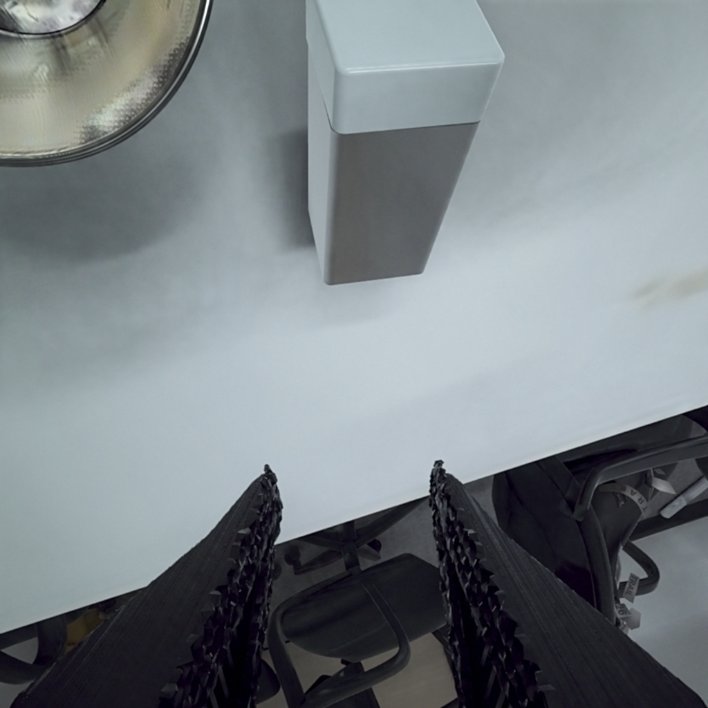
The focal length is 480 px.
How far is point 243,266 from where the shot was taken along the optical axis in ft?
1.002

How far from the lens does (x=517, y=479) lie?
1028mm

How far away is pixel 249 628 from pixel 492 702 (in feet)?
0.175

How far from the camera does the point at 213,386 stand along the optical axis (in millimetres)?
357

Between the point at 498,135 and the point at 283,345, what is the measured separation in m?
0.195

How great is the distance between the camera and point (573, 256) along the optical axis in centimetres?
35.6

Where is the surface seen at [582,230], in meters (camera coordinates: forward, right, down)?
(0.344, 0.163, -0.088)

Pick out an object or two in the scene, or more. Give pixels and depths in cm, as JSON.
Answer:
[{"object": "chair", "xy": [346, 630], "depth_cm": 141.4}]

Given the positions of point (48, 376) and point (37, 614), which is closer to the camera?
point (48, 376)

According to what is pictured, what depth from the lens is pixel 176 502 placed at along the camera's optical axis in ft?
1.391

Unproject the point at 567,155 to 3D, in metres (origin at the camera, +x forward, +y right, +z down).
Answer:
(0.307, 0.136, -0.126)

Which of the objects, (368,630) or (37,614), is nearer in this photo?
(37,614)

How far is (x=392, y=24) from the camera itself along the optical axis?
0.165 metres

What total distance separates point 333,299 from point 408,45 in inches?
7.40

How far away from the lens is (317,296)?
0.330 meters

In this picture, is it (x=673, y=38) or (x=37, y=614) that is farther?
(x=37, y=614)

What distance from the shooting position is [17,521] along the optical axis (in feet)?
1.300

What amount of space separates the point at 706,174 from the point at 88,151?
15.13 inches
